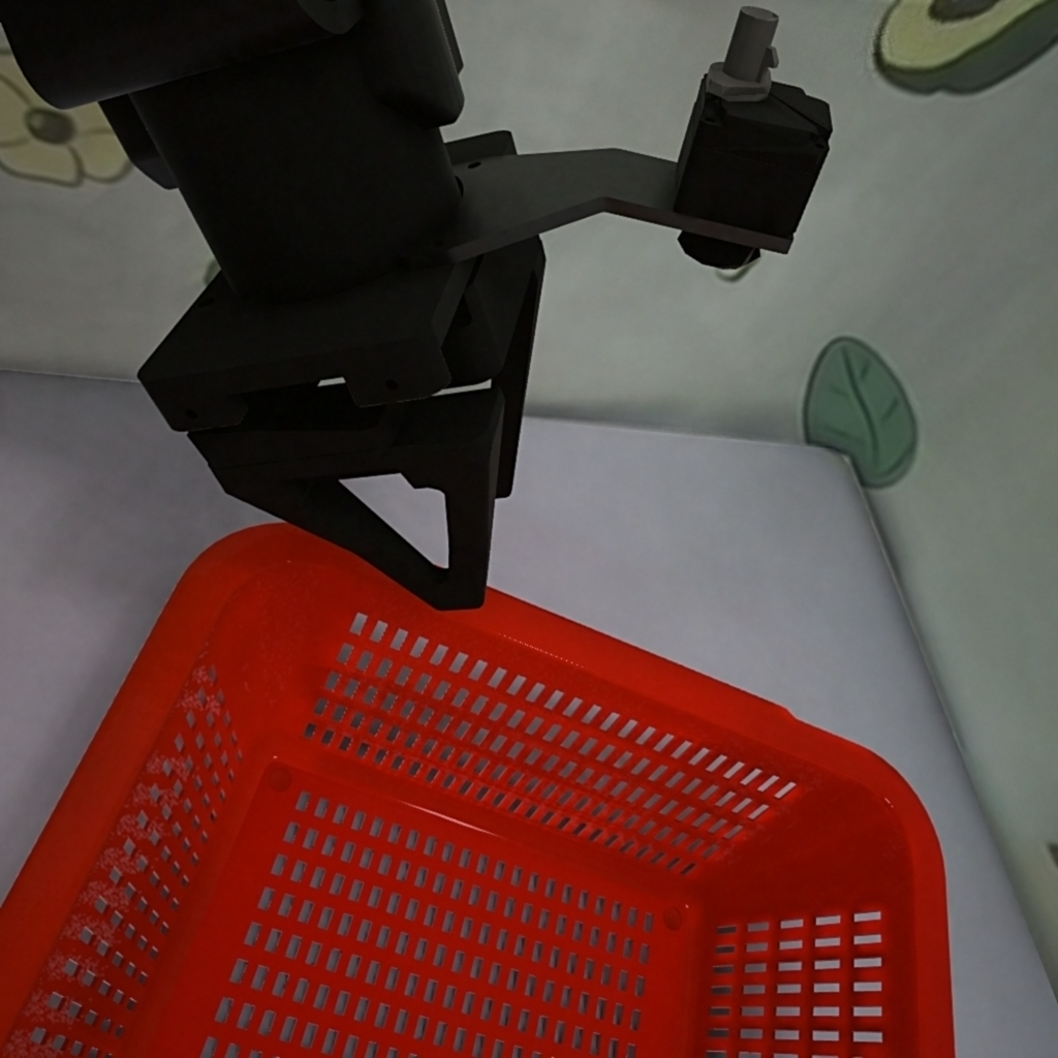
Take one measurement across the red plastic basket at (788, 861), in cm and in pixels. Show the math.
Real size ~ 26.6 cm
Edges: (64, 789), (913, 789)
Apparent size = 913 - 64 = 849 px
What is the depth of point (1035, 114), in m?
0.378
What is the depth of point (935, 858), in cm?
30.4
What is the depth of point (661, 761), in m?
0.316
